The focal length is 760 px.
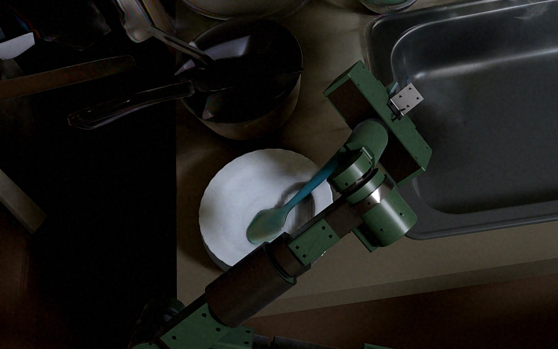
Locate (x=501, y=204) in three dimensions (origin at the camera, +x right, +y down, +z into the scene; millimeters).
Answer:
(367, 50, 1255)

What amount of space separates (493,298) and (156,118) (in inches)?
49.53

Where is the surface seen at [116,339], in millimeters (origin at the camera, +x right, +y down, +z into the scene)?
(-457, 463, 2132)

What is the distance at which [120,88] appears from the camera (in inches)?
82.29

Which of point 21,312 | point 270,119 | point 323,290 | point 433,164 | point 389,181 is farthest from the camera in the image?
point 21,312

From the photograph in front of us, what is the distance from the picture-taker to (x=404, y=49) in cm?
134.9

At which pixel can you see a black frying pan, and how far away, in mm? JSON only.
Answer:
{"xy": [239, 84], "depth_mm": 1158}

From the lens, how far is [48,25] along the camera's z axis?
141.5cm

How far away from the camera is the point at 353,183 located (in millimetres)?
804

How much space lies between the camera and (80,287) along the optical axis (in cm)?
212.3

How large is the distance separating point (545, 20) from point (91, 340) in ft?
4.850

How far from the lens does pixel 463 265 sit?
109.2 cm

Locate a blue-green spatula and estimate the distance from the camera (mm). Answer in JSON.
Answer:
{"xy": [270, 221], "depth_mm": 1159}

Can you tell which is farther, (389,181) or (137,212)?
(137,212)

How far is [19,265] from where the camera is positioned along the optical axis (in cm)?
180.1

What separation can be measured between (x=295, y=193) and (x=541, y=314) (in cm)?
51.2

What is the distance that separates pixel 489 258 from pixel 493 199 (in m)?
0.198

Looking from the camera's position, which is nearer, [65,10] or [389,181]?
[389,181]

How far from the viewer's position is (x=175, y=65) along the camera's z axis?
2023 mm

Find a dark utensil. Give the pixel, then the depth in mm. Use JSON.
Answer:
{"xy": [154, 32], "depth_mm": 1263}
